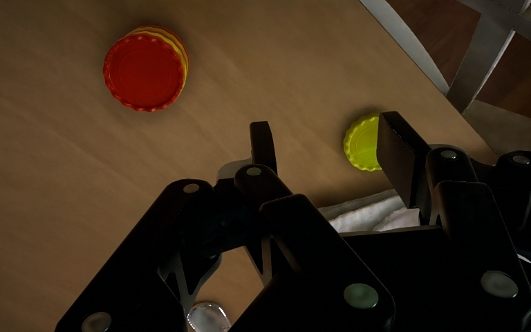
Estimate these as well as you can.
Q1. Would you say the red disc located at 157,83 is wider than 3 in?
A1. Nope.

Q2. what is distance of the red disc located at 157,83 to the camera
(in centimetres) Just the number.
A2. 18

